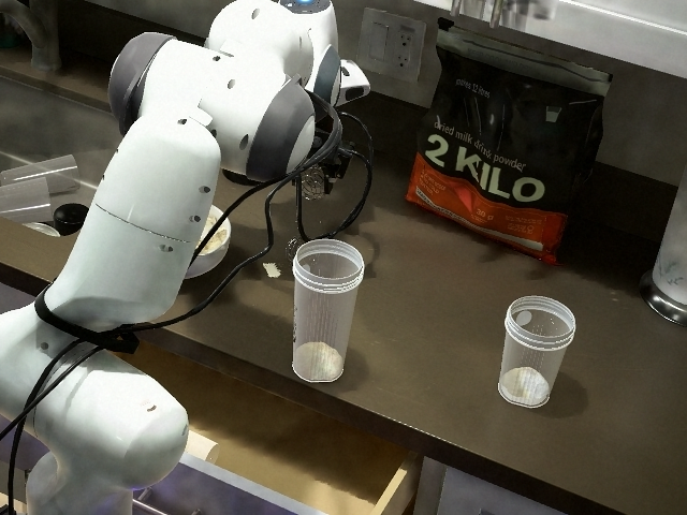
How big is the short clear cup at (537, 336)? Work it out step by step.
Physical span ~ 15.1 cm
Edge pixels: (520, 405), (547, 297)
Span in the image = sqrt((547 - 520)**2 + (405 - 297)**2) = 111 px
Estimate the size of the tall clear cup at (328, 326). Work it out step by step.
Physical span ~ 19.6 cm
Edge pixels: (328, 239), (328, 381)
Span in the image = 381 - 239 = 142 px
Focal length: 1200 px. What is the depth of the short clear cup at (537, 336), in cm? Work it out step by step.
Distance from the camera = focal length * physical span / span in the image = 1200 * 15.1 / 111 = 163.2 cm
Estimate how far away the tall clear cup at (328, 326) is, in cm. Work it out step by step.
Distance from the camera = focal length * physical span / span in the image = 1200 * 19.6 / 142 = 165.6 cm
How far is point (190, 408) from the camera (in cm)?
180.8
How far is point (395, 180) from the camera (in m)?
2.066
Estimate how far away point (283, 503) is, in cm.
150.7
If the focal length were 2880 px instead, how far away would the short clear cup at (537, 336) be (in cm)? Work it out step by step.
Distance from the camera = focal length * physical span / span in the image = 2880 * 15.1 / 111 = 391.8 cm
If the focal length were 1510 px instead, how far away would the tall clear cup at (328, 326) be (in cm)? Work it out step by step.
Distance from the camera = focal length * physical span / span in the image = 1510 * 19.6 / 142 = 208.4 cm
